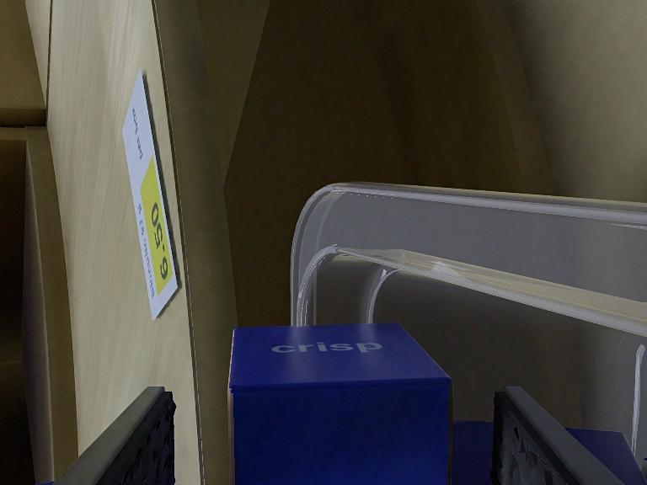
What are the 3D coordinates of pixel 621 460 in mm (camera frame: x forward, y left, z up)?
(190, -79, -58)

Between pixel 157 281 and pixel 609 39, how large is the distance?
0.178 meters

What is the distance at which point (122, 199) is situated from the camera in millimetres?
283

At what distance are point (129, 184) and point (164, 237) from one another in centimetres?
5.9

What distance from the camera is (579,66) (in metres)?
0.265

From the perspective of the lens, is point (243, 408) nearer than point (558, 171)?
Yes

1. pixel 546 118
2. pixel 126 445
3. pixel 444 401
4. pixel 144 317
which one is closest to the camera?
pixel 126 445

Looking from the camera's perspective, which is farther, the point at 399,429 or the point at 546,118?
the point at 546,118

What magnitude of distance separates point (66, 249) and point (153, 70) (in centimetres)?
24.7

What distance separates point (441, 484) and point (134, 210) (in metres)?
0.161

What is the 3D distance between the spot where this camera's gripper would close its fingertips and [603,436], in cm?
9.0

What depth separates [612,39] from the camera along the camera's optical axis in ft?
0.825

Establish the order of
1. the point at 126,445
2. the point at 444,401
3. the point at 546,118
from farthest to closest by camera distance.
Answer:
the point at 546,118 > the point at 444,401 > the point at 126,445

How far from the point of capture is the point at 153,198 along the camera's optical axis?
23.1cm

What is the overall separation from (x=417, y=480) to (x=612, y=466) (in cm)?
6.7

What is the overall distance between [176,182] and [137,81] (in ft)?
0.165

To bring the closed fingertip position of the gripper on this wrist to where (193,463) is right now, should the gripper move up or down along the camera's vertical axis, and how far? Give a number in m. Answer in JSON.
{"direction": "down", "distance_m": 0.021}

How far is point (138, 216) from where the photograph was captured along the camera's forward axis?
25.2 centimetres

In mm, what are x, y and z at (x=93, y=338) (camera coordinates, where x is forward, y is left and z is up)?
(367, 118, -50)

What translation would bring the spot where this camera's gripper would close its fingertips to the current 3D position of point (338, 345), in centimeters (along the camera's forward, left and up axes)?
(1.4, -0.1, 1.9)

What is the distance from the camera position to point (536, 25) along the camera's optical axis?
0.284m

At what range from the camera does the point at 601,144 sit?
0.258 m

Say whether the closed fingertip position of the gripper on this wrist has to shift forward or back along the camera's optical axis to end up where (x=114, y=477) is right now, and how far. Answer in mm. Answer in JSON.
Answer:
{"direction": "back", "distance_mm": 46}

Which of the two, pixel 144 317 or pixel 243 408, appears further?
pixel 144 317

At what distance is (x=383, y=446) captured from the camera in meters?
0.149

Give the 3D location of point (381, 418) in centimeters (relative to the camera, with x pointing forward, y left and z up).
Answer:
(14.8, -1.2, -3.6)

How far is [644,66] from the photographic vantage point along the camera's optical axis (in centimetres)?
24.0
